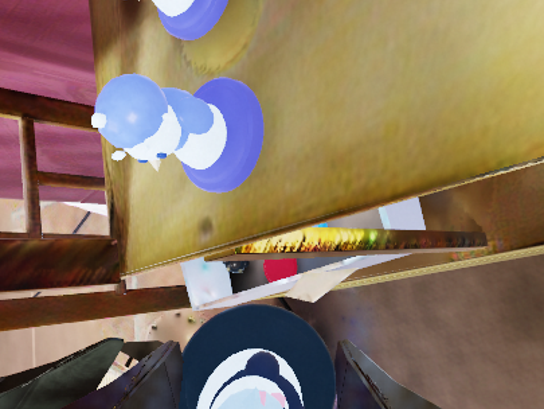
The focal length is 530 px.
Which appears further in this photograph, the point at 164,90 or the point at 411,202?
the point at 411,202

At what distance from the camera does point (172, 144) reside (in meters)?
0.189

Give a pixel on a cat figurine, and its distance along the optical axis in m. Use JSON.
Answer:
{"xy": [265, 398], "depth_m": 0.112}

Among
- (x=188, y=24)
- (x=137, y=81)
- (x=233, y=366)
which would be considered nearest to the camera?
(x=233, y=366)

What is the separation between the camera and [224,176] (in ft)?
0.676

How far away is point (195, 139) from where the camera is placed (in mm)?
199

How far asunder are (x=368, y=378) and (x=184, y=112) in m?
0.118

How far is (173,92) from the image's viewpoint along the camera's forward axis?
19.3 centimetres

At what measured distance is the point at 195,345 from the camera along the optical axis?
0.149 meters

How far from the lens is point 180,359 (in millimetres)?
144

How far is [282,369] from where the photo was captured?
134 mm

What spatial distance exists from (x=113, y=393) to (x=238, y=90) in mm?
132

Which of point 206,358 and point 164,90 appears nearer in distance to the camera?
point 206,358

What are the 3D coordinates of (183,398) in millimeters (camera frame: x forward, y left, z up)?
(147, 24, -54)

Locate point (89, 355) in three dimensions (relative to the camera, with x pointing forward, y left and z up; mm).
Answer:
(357, 122, -101)

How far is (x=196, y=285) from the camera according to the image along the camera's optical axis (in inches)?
23.72

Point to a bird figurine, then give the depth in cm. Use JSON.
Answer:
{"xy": [157, 127], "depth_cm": 18.2}

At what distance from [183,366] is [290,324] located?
0.105 feet
